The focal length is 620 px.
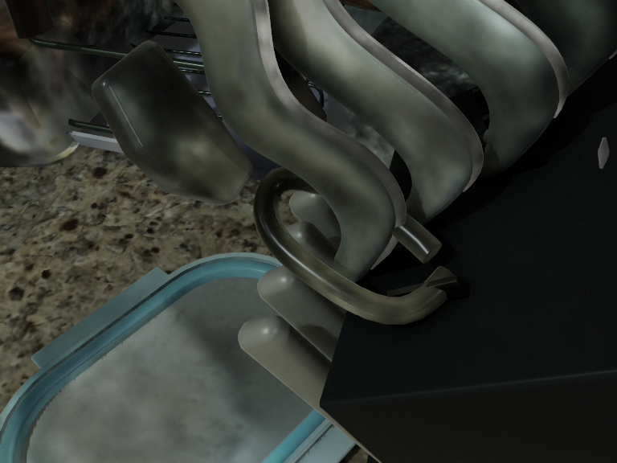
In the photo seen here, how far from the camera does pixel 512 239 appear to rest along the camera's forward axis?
155mm

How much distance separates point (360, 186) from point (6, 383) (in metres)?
0.274

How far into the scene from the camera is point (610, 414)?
12.4 centimetres

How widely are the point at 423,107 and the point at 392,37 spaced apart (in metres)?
0.270

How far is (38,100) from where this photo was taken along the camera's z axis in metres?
0.435

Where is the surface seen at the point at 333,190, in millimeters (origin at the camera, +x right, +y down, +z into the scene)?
(6, -10, 152)

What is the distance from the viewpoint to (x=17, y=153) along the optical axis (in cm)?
46.0

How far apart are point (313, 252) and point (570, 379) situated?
10.9 cm

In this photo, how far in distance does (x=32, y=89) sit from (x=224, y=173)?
0.328 metres

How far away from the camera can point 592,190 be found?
150mm

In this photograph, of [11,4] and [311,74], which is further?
[11,4]

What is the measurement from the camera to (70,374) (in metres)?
0.329

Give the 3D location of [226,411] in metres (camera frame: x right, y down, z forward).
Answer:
(-0.042, 0.093, 0.316)

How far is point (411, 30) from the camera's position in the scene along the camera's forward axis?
14.8 centimetres

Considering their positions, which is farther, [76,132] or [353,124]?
[76,132]

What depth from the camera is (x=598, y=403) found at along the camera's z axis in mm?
123

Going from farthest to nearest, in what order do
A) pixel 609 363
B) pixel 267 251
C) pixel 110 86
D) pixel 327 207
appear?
pixel 267 251
pixel 327 207
pixel 110 86
pixel 609 363

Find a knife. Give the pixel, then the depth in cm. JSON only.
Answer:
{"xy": [347, 163], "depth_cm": 14.7}
